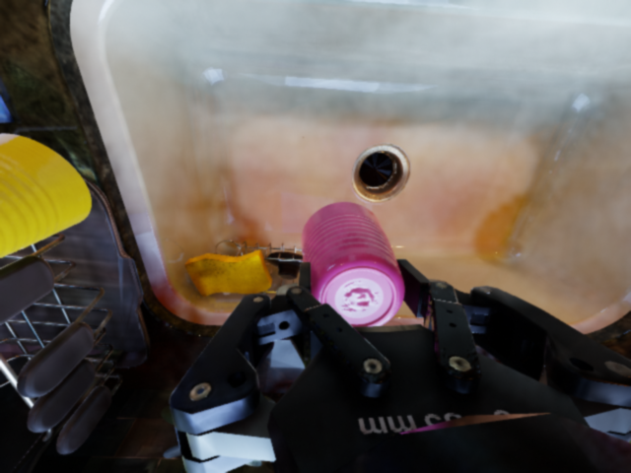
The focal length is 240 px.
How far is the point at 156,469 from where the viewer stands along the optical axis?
32.6cm

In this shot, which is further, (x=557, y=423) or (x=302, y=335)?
(x=302, y=335)

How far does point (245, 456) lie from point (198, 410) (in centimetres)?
2.0

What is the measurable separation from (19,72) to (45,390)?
0.889 feet

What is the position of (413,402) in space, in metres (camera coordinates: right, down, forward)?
(0.027, 0.046, 0.066)

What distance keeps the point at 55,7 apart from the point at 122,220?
0.624 ft

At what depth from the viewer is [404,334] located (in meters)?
0.09

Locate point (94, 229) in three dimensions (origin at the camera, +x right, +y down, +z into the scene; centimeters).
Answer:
(-24.6, -0.8, 26.4)

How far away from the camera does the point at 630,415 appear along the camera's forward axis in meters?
0.07

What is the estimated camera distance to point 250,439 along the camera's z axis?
0.06 metres

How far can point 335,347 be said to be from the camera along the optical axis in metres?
0.08

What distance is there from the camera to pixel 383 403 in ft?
0.21

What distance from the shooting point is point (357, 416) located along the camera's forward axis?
6.2 centimetres

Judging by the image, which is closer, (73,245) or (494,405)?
(494,405)

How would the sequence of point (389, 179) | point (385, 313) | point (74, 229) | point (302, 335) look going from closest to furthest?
point (302, 335) → point (385, 313) → point (74, 229) → point (389, 179)

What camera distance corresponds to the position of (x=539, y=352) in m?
0.10

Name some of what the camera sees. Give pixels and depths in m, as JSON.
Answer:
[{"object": "dish rack", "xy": [89, 282], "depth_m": 0.297}, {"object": "yellow sponge", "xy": [233, 269], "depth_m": 0.364}, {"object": "sink drain strainer", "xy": [373, 171], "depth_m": 0.525}]

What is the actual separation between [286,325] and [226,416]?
5.4 cm
